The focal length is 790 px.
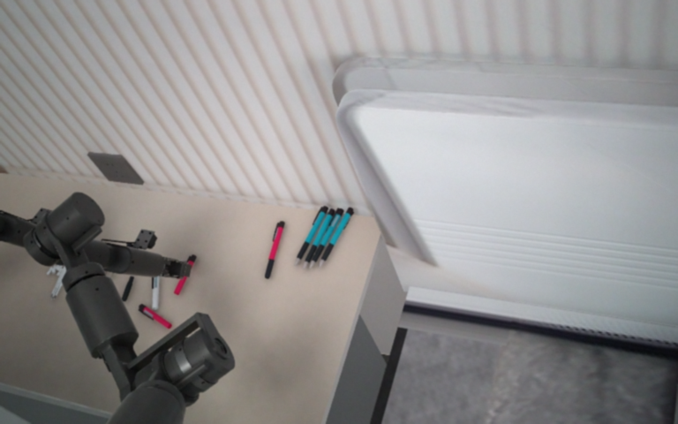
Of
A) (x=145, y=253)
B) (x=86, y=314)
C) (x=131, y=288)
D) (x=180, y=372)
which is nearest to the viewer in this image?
(x=180, y=372)

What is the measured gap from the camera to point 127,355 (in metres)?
1.04

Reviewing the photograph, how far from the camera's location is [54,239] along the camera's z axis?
3.530 feet

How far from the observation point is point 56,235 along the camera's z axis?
1.08 meters

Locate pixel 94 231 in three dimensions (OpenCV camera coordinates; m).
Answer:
(-0.334, 0.027, 1.080)

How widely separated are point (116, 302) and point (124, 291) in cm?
45.9

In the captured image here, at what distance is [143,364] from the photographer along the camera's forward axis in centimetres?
101.9

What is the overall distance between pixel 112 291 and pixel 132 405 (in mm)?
255

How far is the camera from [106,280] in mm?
1056

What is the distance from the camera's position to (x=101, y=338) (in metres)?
1.01

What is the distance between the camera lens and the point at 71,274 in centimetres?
105.1

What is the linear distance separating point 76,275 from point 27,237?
0.349 ft

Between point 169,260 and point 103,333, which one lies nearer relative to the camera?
point 103,333

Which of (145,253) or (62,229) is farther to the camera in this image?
(145,253)

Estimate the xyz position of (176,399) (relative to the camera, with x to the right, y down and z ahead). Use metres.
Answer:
(-0.182, 0.210, 0.883)

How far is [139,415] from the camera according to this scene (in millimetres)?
812

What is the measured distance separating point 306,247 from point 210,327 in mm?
461
